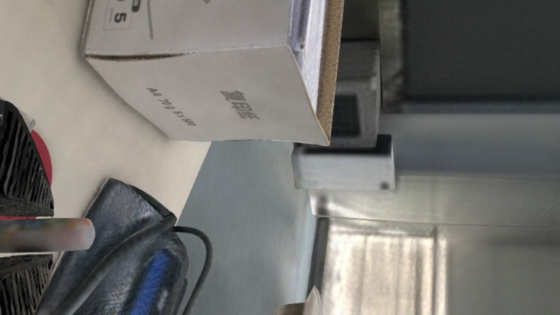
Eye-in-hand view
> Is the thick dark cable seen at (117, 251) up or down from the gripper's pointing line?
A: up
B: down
B
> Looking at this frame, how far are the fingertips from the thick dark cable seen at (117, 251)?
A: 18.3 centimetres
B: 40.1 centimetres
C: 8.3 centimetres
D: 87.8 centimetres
B
